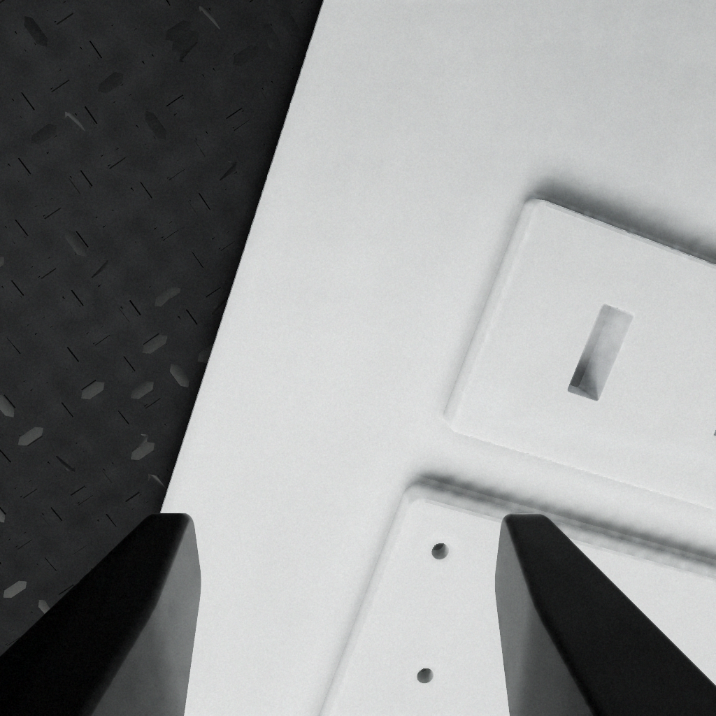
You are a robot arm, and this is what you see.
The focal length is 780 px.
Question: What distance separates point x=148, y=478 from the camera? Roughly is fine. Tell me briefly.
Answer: Point x=148, y=478 has a depth from the camera of 7 inches.

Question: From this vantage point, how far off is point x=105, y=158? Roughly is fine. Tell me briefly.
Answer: Point x=105, y=158 has a depth from the camera of 6 inches.

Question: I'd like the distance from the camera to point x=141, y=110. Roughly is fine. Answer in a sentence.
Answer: From the viewpoint of this photo, point x=141, y=110 is 6 inches away.

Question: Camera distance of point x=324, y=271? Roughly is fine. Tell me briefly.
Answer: The camera's distance to point x=324, y=271 comes out to 6 inches.

